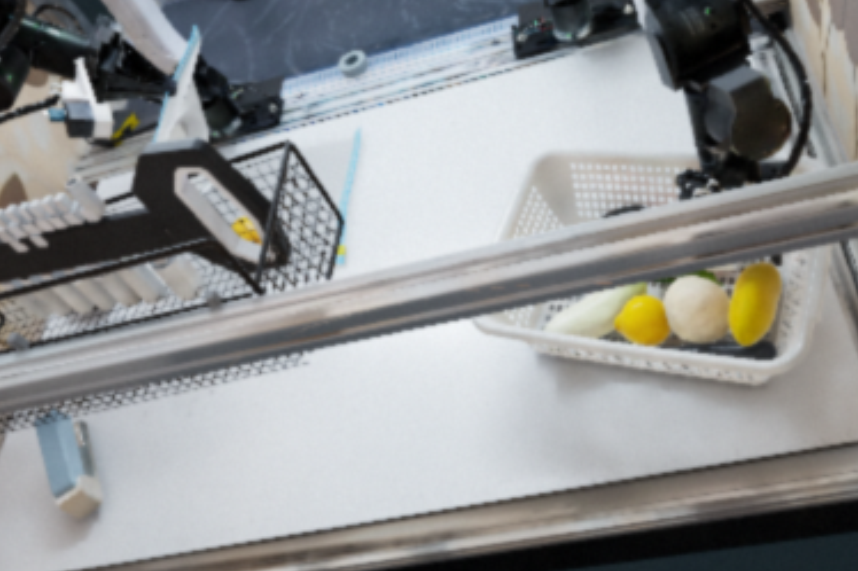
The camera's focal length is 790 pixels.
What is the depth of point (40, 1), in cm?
143.2
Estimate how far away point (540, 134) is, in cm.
113.1
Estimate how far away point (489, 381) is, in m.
0.92
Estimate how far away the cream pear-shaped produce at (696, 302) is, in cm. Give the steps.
Actual size ≈ 6.8 cm
Endpoints: (696, 275), (696, 341)
Apparent size = 341 - 275 = 66 px
Depth = focal length * actual size / apparent size = 790 * 6.8 / 66 = 81.4 cm
